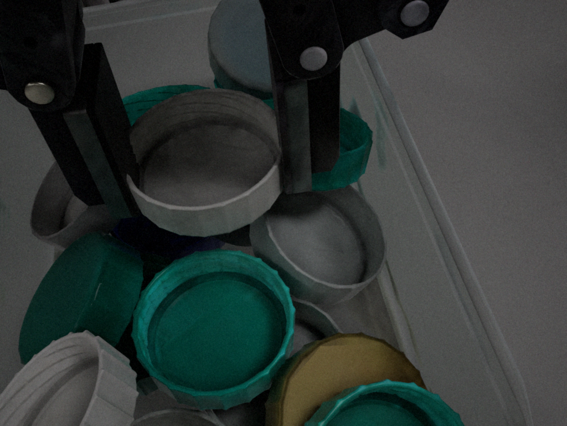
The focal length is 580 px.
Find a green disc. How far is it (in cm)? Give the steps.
Pixel: (210, 343)
Edge pixels: (150, 375), (282, 280)
Size in pixels = sqrt((282 - 150)^2 + (375 - 280)^2) = 163 px
Actual size ≈ 4.0 cm
Distance = focal length * actual size / size in pixels = 580 * 4.0 / 163 = 14.2 cm
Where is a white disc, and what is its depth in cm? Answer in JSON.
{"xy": [184, 151], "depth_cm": 15.4}
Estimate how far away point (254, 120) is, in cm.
15.5
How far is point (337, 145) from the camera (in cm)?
13.6
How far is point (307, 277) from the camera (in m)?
0.15
